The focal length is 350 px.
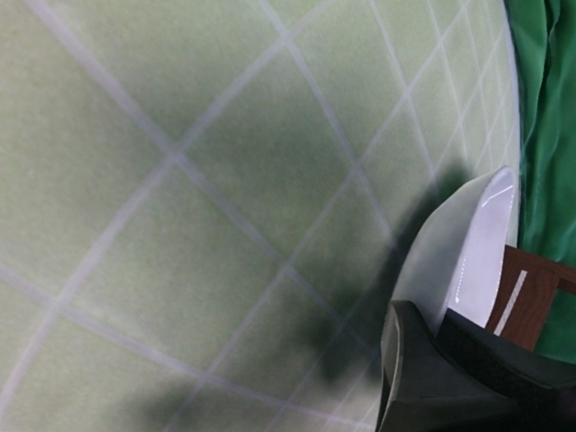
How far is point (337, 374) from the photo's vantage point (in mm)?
140

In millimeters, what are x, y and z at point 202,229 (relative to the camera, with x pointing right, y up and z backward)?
(-19, -3, -76)

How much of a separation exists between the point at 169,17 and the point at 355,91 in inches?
2.36

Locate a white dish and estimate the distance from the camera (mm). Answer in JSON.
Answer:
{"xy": [463, 234], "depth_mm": 104}

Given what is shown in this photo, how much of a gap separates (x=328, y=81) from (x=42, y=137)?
71mm

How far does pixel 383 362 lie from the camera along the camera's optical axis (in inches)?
4.31

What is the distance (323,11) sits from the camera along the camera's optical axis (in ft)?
0.27

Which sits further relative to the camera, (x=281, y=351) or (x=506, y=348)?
(x=281, y=351)

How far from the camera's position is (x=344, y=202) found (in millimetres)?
109

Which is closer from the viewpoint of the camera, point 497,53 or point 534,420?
point 534,420

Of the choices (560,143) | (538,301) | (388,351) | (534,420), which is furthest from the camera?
(560,143)

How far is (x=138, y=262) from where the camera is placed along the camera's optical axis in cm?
6.7

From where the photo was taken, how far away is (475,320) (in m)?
0.20

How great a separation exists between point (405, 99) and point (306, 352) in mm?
99

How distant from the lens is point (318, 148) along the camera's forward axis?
94 millimetres

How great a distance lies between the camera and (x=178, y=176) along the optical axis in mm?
69

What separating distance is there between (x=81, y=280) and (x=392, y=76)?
110 mm

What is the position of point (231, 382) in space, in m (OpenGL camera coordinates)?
(-0.017, -0.050, -0.096)
